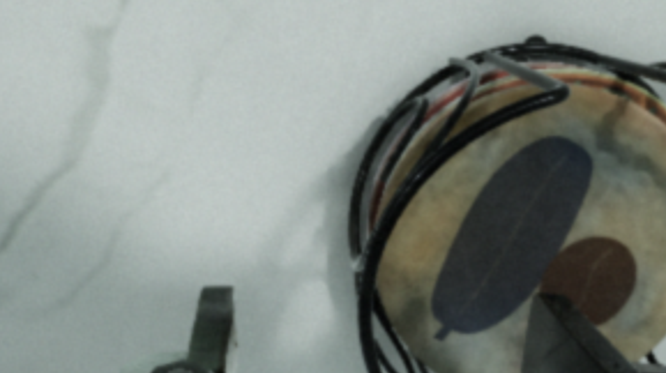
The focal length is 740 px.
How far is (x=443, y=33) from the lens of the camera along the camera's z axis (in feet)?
0.81

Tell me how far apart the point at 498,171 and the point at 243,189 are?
8.6cm

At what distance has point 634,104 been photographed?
0.713ft

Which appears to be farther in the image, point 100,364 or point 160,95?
point 100,364

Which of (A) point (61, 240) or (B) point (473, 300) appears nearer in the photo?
(B) point (473, 300)

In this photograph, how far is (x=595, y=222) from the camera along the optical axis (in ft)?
0.74

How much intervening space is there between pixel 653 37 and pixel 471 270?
9.9cm

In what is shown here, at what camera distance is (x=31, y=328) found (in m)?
0.26

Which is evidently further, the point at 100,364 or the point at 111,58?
the point at 100,364

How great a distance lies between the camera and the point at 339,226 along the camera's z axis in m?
0.26

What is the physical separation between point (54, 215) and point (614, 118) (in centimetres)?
18.1

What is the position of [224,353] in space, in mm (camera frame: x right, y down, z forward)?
(-20, 30, 132)

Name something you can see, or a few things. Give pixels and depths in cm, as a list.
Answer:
- wire coaster holder (376, 238): 17.5 cm

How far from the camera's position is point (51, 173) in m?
0.25

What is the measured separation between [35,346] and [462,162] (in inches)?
6.55

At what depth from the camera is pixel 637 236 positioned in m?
0.23

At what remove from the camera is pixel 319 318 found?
269 mm

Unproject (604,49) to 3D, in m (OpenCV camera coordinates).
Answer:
(0.088, -0.044, 0.252)
